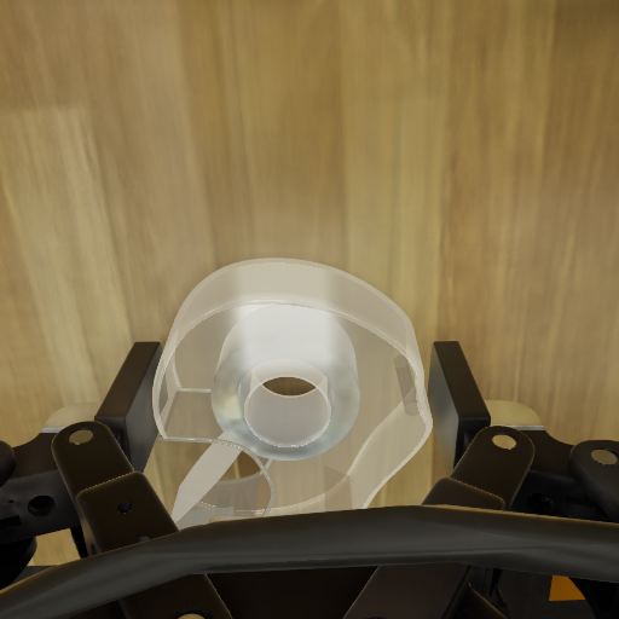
Do you think point column 209, row 202 or point column 97, row 541 is closer to the camera?
Answer: point column 97, row 541
I want to know how far the clear tape dispenser near column 351, row 348 is from the camera. Report lengths in centimeters.
Answer: 15.1 centimetres
What's the distance from my viewpoint to point column 561, row 142 in centimeters?
Answer: 16.7 centimetres
Work out how far point column 144, row 126 is from the camera's viewpoint. Report lengths in centimeters.
Answer: 16.6 centimetres
How far from the camera would you say point column 10, row 254 is in centimeters?
Answer: 18.2 centimetres
Is point column 533, row 131 nearer than 30 centimetres to the camera or not? Yes or no?
Answer: yes
Estimate the distance from the camera to point column 138, row 242. Report lengths in centimeters.
Answer: 18.0 centimetres
